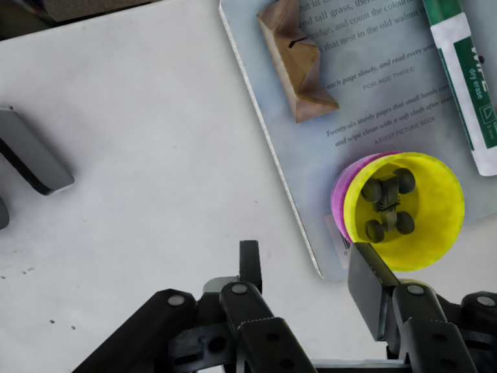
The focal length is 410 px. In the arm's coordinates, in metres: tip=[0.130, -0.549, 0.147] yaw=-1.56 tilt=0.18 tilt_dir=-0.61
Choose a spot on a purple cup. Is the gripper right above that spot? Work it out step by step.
Purple cup: at (341, 186)
Where the gripper would land: (266, 219)
Gap right in the picture: about 0.032 m
Gap up in the picture: about 0.026 m
Picture right, in the arm's axes = (cos(yaw), sin(yaw)) = (cos(-1.56), sin(-1.56)) = (0.011, -1.000)
Picture up, in the arm's axes = (-sin(yaw), cos(yaw)) = (1.000, 0.011)
Move = gap right * picture right + gap up * picture up = 0.032 * (0.011, -1.000) + 0.026 * (1.000, 0.011) = (0.026, -0.032) m
New position = tip + move = (0.130, -0.549) + (0.026, -0.032) = (0.156, -0.581) m
Distance to move = sqrt(0.026^2 + (-0.032)^2) = 0.041 m
Lined up (within 0.02 m)? 0.041 >= 0.02, so no
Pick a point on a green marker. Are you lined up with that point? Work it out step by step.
Green marker: at (459, 60)
Where the gripper would land: (266, 219)
Gap right in the picture: about 0.102 m
Gap up in the picture: about 0.095 m
Picture right, in the arm's axes = (cos(yaw), sin(yaw)) = (cos(-1.56), sin(-1.56)) = (0.011, -1.000)
Picture up, in the arm's axes = (-sin(yaw), cos(yaw)) = (1.000, 0.011)
Move = gap right * picture right + gap up * picture up = 0.102 * (0.011, -1.000) + 0.095 * (1.000, 0.011) = (0.096, -0.101) m
New position = tip + move = (0.130, -0.549) + (0.096, -0.101) = (0.226, -0.650) m
Distance to move = sqrt(0.096^2 + (-0.101)^2) = 0.139 m
Lined up (within 0.02 m)? 0.139 >= 0.02, so no
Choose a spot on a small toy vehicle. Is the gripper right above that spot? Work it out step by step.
Small toy vehicle: at (390, 186)
Where the gripper would land: (266, 219)
Gap right in the picture: about 0.055 m
Gap up in the picture: about 0.027 m
Picture right, in the arm's axes = (cos(yaw), sin(yaw)) = (cos(-1.56), sin(-1.56)) = (0.011, -1.000)
Picture up, in the arm's axes = (-sin(yaw), cos(yaw)) = (1.000, 0.011)
Move = gap right * picture right + gap up * picture up = 0.055 * (0.011, -1.000) + 0.027 * (1.000, 0.011) = (0.028, -0.055) m
New position = tip + move = (0.130, -0.549) + (0.028, -0.055) = (0.158, -0.604) m
Distance to move = sqrt(0.028^2 + (-0.055)^2) = 0.062 m
Lined up (within 0.02 m)? 0.062 >= 0.02, so no
